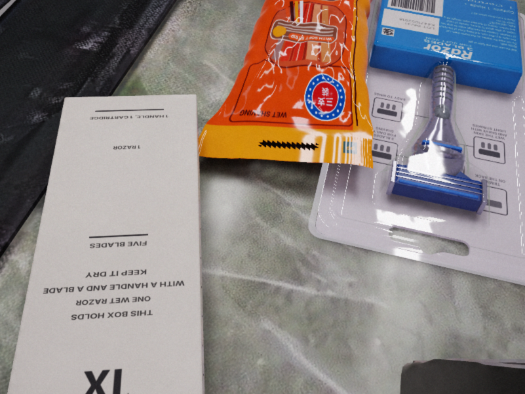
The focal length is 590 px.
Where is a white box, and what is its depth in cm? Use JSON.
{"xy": [136, 227], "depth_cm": 20.9}
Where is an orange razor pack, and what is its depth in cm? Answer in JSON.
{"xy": [316, 50], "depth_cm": 29.1}
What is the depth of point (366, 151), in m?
0.259
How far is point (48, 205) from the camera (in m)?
0.214
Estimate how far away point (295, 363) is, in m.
0.215
